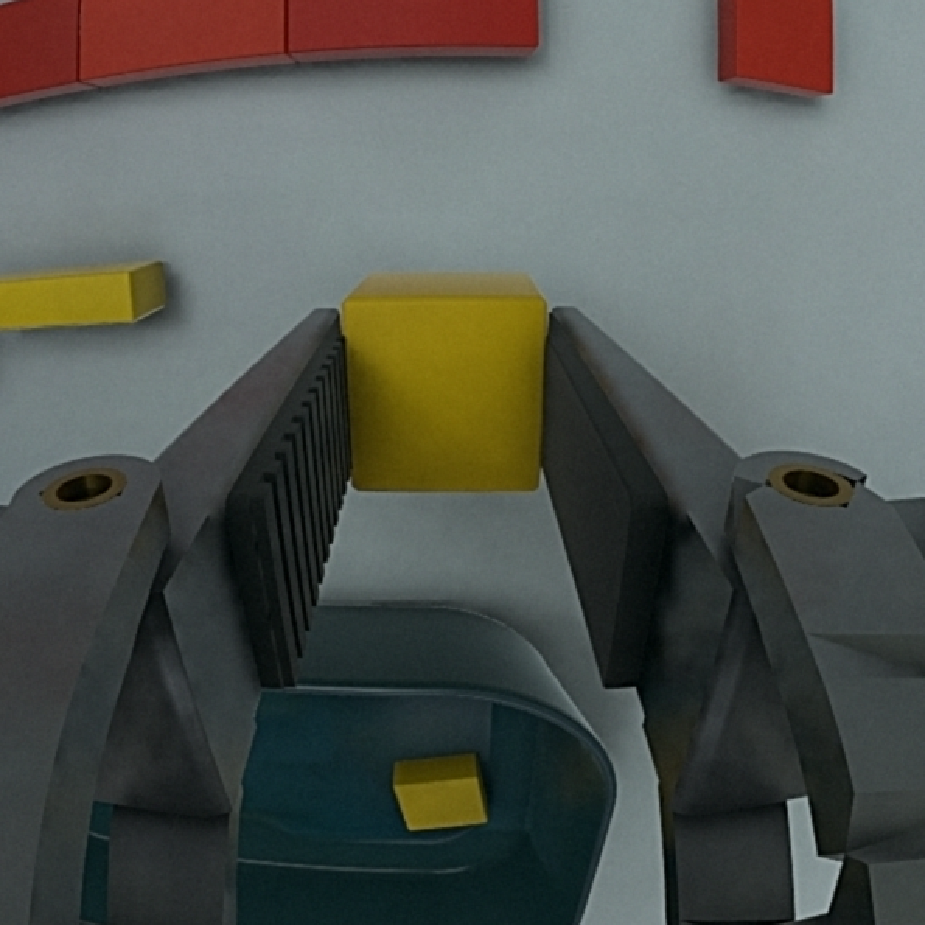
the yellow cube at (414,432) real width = 28 mm
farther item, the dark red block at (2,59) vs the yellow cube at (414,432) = the dark red block
